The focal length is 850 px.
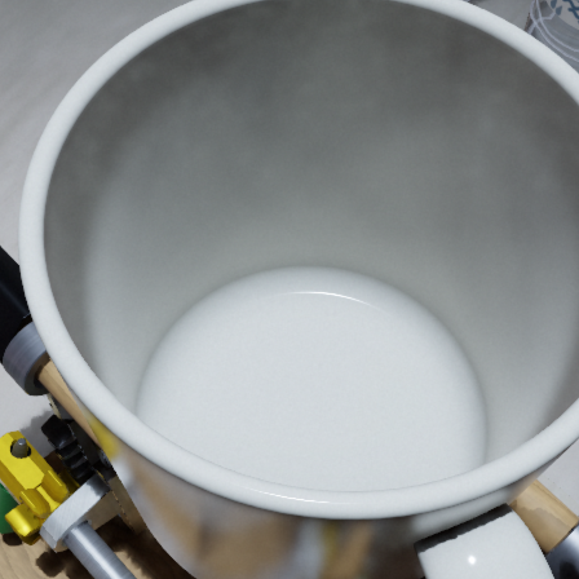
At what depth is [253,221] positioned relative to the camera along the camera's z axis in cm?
19.2

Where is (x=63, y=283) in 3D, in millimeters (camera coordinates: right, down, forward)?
(-34, -1, 129)

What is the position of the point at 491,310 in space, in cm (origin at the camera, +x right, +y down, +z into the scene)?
(4.3, 0.5, 18.1)

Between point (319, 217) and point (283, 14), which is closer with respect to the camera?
point (283, 14)

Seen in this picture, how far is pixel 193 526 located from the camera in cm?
12.4

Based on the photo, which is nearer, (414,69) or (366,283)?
(414,69)

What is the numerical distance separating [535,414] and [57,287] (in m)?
0.09

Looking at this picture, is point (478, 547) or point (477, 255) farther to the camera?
point (477, 255)

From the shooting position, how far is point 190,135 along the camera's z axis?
0.521 ft

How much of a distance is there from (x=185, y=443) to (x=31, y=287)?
0.09 m

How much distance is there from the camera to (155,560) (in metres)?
0.33

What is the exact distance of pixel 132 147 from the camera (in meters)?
0.15

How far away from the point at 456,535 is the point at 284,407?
0.09 meters

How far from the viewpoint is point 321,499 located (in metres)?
0.10

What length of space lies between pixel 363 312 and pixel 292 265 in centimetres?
2.1

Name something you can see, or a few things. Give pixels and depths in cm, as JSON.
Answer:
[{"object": "white mug", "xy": [397, 313], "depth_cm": 21.2}]

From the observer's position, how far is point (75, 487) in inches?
11.11

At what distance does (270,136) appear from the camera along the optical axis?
17.0 cm
